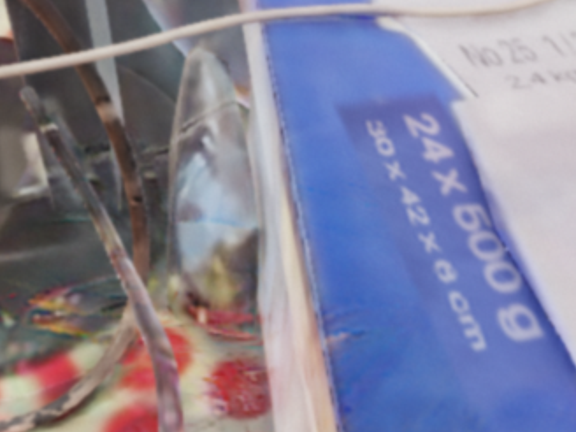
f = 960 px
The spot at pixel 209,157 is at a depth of 47.9 centimeters.
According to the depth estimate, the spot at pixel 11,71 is 29.8 centimeters from the camera.
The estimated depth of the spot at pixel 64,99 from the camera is 45.4 centimeters.
